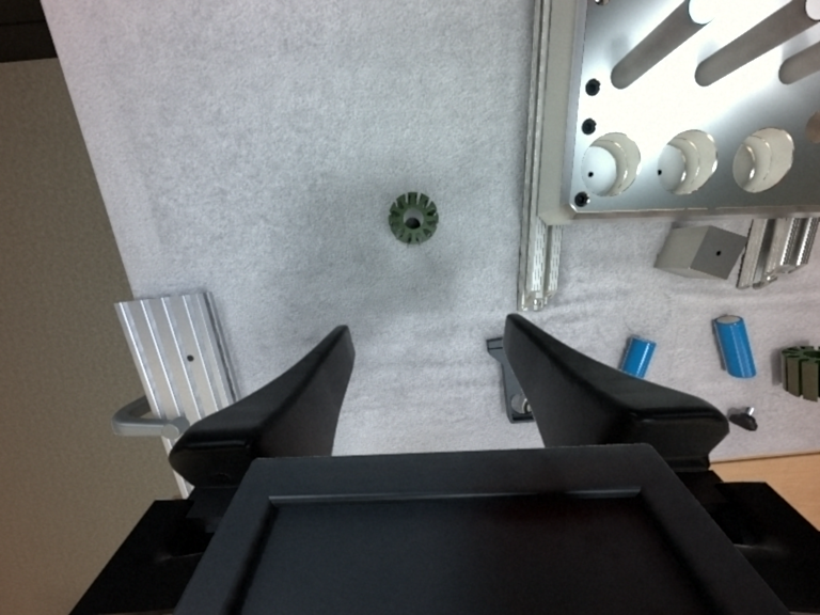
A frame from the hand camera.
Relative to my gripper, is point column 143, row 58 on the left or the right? left
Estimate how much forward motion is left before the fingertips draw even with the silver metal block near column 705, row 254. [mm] 105 mm
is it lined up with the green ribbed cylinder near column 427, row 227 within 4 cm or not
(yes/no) yes
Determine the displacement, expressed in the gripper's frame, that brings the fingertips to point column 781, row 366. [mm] 398 mm to the right, 119 mm down, 97 mm forward
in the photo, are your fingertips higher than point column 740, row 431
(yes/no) yes
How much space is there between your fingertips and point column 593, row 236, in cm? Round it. 22 cm
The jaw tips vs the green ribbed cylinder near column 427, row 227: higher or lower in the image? lower
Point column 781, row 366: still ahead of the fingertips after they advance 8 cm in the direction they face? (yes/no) yes
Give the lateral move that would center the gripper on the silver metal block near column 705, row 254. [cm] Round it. 24 cm to the right
